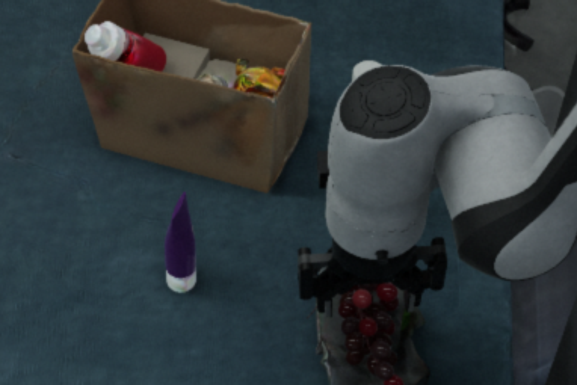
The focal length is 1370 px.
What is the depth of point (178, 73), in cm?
158.0
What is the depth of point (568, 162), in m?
1.005
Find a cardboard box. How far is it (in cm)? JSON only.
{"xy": [259, 136], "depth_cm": 149.6}
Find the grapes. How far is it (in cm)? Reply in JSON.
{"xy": [370, 320], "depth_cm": 136.0}
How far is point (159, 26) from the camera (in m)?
1.605
